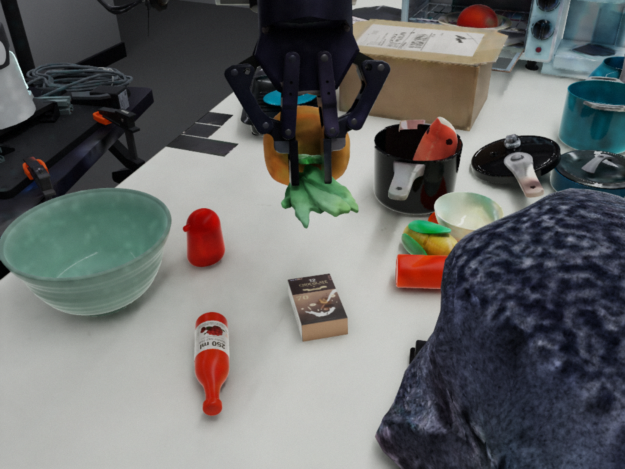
Between the red bottle seen at 211,349 and the black pot lid seen at 523,164, the greater distance from the camera belongs to the black pot lid.
Between the mint green bowl seen at 73,236 and the spot at 560,364, the lens is nearest to the spot at 560,364.
The small brown box seen at 326,307 is at a depth of 0.604 m.
Checking the spot at 474,107 against the spot at 382,206, the farther from the camera turns out to be the spot at 474,107.
The spot at 111,232 appears at a camera distance of 0.686 m.
The spot at 113,441 is at a depth of 0.498 m.
In camera coordinates, the spot at 239,437 has a depth of 0.500 m.
The z-distance from the camera to the spot at 287,462 is 0.479 m.
